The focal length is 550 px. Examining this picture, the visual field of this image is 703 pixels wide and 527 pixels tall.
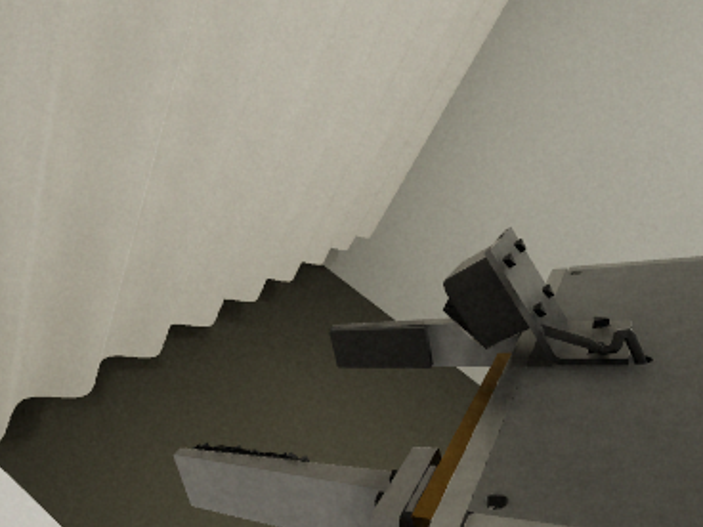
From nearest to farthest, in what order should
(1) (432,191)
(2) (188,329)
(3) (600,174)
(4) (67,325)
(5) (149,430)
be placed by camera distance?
(4) (67,325), (5) (149,430), (2) (188,329), (3) (600,174), (1) (432,191)

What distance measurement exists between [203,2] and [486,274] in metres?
0.594

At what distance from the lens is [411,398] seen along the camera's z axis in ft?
5.444

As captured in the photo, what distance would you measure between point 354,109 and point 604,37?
0.785 metres

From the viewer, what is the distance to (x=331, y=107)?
97.9 centimetres

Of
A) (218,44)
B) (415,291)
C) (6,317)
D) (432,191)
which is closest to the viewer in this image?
(6,317)

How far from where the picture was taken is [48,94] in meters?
0.491

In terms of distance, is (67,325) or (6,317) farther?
(67,325)

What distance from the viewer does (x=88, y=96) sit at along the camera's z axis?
0.564 meters

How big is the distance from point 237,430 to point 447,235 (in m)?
0.931

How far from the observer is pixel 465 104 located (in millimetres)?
1678

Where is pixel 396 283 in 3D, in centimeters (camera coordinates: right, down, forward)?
(15.6, 7.9, 193.3)

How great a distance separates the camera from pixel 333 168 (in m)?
1.171

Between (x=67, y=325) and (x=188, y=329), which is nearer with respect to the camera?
(x=67, y=325)

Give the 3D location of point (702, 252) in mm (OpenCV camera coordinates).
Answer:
(932, -19, 1497)

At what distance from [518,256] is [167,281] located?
0.770m

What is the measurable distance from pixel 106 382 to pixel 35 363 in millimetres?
490

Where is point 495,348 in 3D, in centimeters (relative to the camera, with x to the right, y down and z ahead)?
(5.9, 3.6, 22.2)

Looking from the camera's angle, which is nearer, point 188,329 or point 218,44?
point 218,44

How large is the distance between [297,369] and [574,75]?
108.2 centimetres

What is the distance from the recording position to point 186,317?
104.0 cm

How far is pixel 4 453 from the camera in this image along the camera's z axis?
97.4 centimetres

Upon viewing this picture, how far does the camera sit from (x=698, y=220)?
148.4 cm
